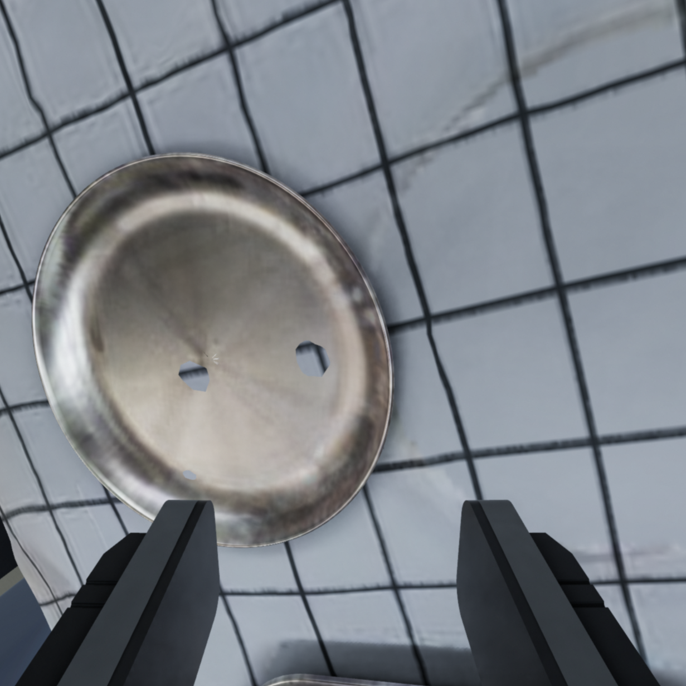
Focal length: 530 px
Measured from the camera, the farther of the silver metal plate at pixel (x=136, y=268) and the spot at pixel (x=436, y=336) is the silver metal plate at pixel (x=136, y=268).
Measured from the camera, the farther of the spot at pixel (x=152, y=351) and the spot at pixel (x=675, y=312) is the spot at pixel (x=152, y=351).
Measured from the camera, the farther of the spot at pixel (x=421, y=337) and the spot at pixel (x=612, y=121) is the spot at pixel (x=421, y=337).
Measured from the camera, the farther of the spot at pixel (x=555, y=599) and the spot at pixel (x=235, y=427) is the spot at pixel (x=235, y=427).
